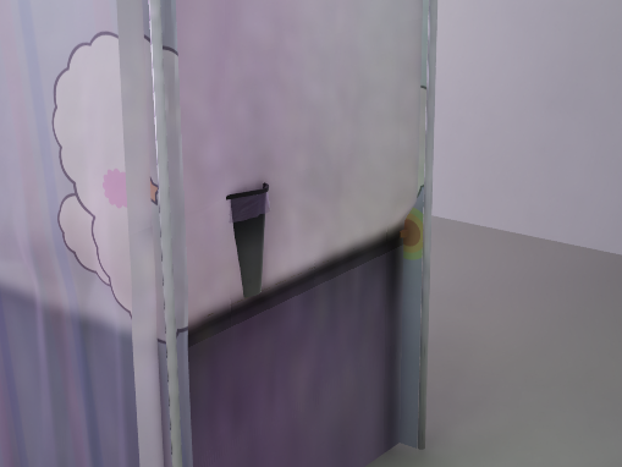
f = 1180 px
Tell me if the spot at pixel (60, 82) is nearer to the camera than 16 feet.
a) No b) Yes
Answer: b
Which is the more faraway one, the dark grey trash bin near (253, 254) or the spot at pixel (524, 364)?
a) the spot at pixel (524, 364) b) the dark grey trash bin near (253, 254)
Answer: a
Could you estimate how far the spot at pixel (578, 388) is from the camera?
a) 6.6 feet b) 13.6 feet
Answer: b
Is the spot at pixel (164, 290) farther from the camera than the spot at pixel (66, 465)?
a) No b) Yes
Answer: a
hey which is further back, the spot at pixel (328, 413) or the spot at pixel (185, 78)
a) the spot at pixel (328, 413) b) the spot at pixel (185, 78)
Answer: a
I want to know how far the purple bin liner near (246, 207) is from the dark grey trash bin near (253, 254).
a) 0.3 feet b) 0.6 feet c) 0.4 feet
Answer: c
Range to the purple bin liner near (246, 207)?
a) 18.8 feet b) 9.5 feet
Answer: b
